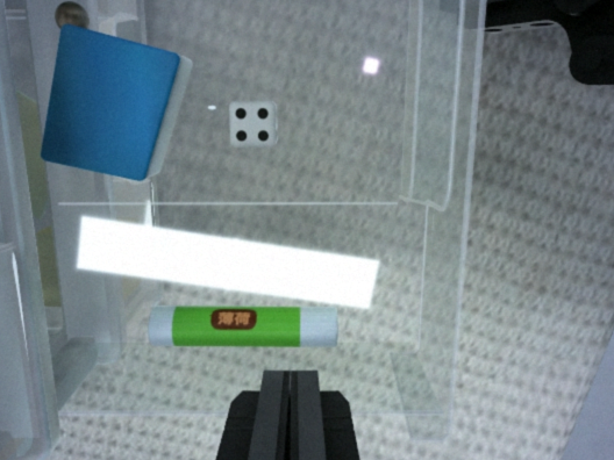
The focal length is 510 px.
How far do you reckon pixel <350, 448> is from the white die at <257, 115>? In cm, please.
11.1cm

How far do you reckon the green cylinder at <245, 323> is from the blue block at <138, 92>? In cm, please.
9.0cm

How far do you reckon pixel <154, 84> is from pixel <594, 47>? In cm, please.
12.7cm

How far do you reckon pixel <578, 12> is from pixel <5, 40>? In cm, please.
14.6cm

